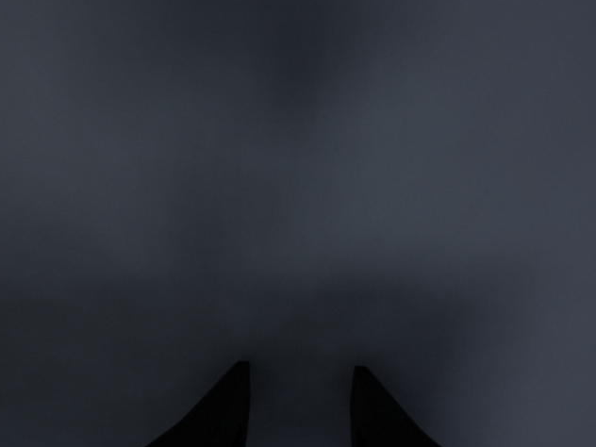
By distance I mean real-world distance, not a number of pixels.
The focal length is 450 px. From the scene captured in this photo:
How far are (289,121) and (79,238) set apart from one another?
50 mm

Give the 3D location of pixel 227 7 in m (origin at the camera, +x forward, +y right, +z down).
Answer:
(0.077, -0.012, -0.035)

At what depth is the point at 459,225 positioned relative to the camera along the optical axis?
92mm

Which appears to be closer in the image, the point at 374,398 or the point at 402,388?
the point at 374,398

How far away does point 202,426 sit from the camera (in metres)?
0.07

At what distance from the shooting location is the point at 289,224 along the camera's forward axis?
93 millimetres

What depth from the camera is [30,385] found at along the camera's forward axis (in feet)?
0.36

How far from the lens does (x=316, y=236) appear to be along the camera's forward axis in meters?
0.09

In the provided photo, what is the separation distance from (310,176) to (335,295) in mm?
28

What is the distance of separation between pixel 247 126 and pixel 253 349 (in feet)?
0.17

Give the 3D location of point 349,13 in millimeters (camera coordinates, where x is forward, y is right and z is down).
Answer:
(77, 9, -35)

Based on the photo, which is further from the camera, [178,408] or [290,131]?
[178,408]

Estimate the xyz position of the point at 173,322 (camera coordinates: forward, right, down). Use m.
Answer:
(0.103, -0.029, 0.023)

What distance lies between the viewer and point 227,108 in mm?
84

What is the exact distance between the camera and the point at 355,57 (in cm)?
8.0

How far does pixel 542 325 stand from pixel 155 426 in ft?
0.33

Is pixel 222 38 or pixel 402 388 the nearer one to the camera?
pixel 222 38

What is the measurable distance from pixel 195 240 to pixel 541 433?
10.5 cm

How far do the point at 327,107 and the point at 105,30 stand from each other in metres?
0.04

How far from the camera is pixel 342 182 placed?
89 millimetres

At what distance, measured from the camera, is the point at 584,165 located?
3.41 inches
